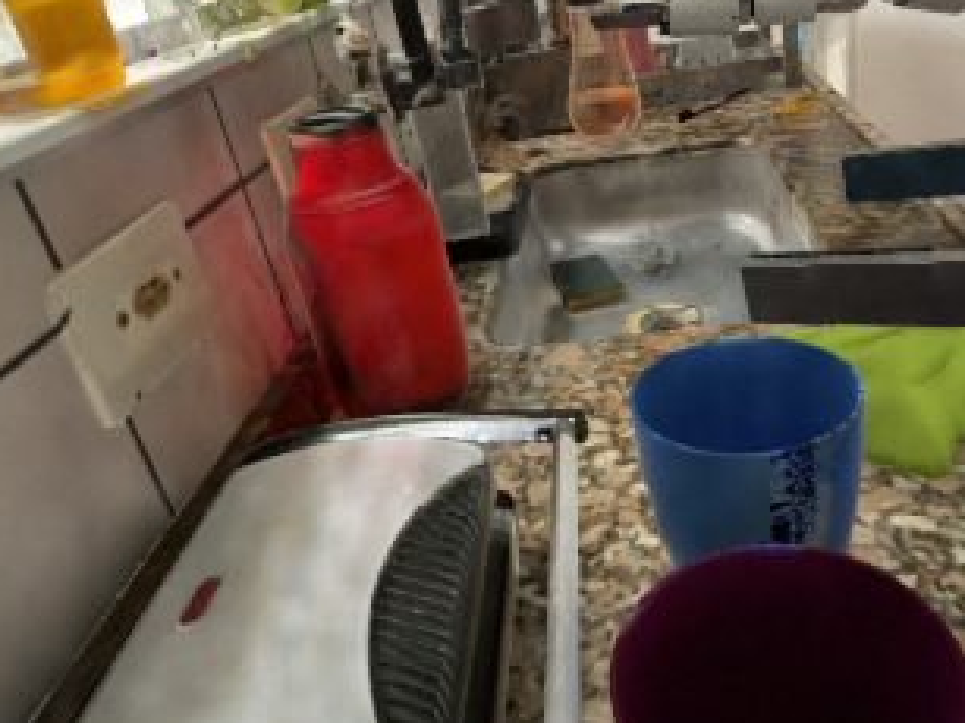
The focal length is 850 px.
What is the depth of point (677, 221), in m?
1.207
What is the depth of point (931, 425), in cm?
49.4
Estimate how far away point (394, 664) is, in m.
0.317
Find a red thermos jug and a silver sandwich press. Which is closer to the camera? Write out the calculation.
Red thermos jug: pixel (363, 199), depth ≈ 52.8 cm
Silver sandwich press: pixel (331, 652), depth ≈ 31.7 cm
Depths: 31.7 < 52.8
Closer: silver sandwich press
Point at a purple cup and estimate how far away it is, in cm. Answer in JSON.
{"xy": [862, 699], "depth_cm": 27.0}
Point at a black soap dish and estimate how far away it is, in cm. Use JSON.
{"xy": [513, 215], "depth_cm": 95.2}
